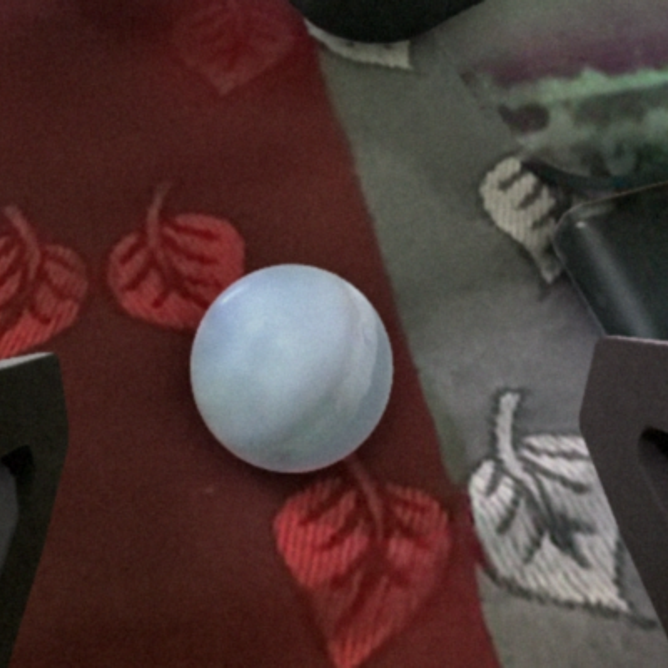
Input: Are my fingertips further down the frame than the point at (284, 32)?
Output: Yes.
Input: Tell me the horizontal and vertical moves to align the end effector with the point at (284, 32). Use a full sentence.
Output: Before approaching the point at (284, 32), the arm must first move 0.0 centimeters left and 4.2 centimeters up.
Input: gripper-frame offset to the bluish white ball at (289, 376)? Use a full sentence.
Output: In the end effector's own frame, reaching the bluish white ball at (289, 376) takes a move of 0.2 centimeters left, 3.5 centimeters down and 6.8 centimeters forward.
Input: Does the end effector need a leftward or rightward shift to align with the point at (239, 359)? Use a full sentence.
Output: In the photo, the point at (239, 359) is found to the left of the gripper.
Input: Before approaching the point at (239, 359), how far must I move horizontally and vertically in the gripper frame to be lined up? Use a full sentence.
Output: Aligning the claw with the point at (239, 359) in the gripper frame takes 1.5 centimeters left and 3.3 centimeters down.
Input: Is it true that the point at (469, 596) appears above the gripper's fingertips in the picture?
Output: No.
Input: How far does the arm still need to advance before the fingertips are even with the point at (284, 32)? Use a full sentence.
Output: Along the gripper's pointing direction, the point at (284, 32) lies ahead of the fingertips by 22.6 centimeters.
